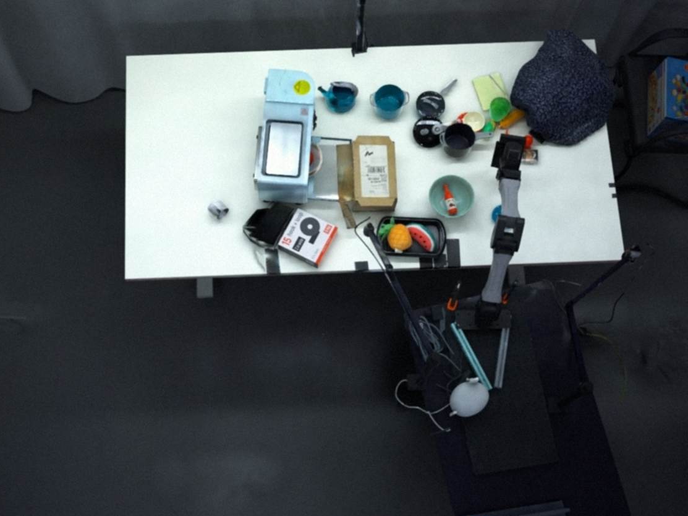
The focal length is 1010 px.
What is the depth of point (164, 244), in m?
3.73
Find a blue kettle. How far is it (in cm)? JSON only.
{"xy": [342, 96], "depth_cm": 389.1}
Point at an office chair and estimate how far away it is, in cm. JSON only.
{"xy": [635, 86], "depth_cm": 425.2}
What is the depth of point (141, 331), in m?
4.43
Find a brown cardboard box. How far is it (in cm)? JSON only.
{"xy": [371, 184], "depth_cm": 366.5}
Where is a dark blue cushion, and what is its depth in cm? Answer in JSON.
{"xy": [585, 98], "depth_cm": 376.5}
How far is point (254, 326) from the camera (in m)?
4.43
